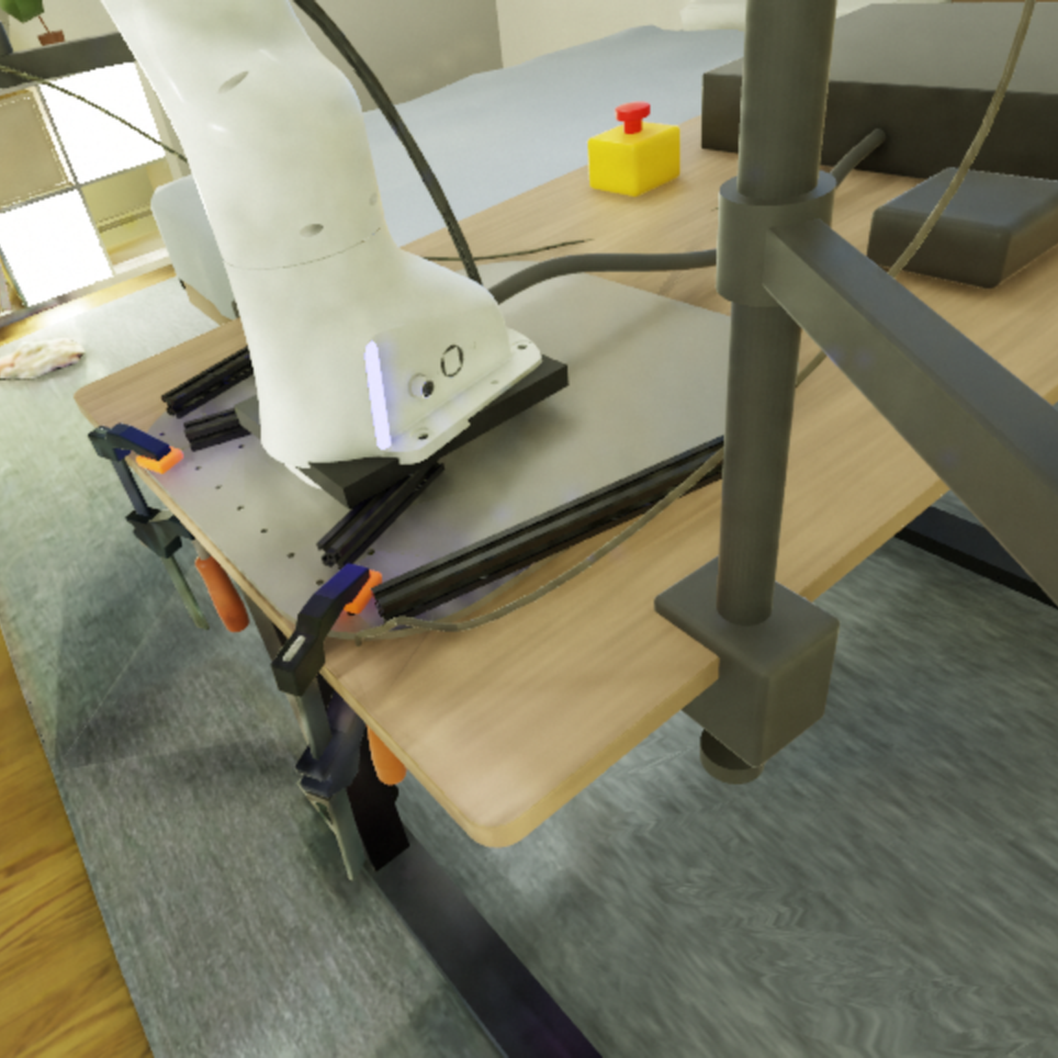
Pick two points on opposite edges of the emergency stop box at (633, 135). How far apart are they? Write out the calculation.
Real size: about 10.5 cm
Endpoints: (633, 101), (633, 196)
Apparent size = 196 - 101 = 95 px
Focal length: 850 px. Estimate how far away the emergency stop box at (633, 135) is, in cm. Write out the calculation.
Distance = focal length * real size / apparent size = 850 * 10.5 / 95 = 93.9 cm
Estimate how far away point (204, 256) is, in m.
2.016
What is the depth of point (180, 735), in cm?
148.2
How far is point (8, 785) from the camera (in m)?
1.469
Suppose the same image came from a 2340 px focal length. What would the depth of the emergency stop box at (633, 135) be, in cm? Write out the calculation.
Distance = focal length * real size / apparent size = 2340 * 10.5 / 95 = 258.6 cm
